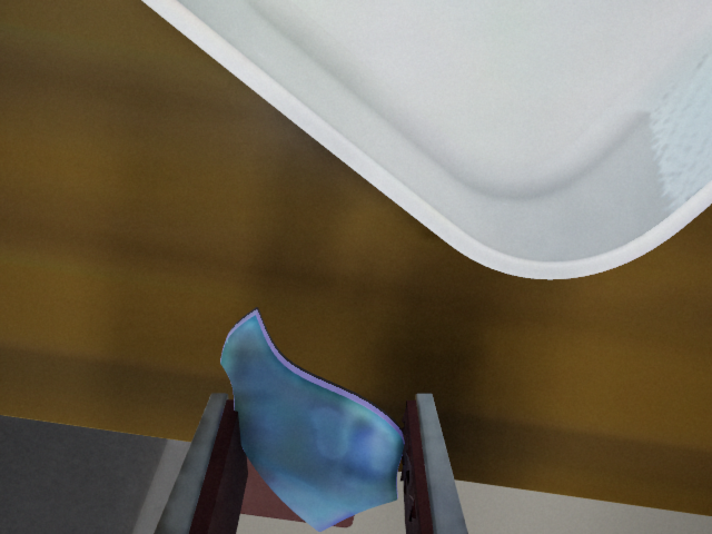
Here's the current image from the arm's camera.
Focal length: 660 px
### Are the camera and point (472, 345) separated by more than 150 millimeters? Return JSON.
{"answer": true}

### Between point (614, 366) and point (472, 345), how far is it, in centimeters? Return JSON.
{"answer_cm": 6.9}

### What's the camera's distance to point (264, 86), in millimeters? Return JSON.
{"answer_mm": 189}

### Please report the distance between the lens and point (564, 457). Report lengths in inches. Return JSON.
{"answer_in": 13.2}

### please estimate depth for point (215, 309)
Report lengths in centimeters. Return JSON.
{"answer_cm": 29.6}

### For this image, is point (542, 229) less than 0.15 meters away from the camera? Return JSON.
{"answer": false}

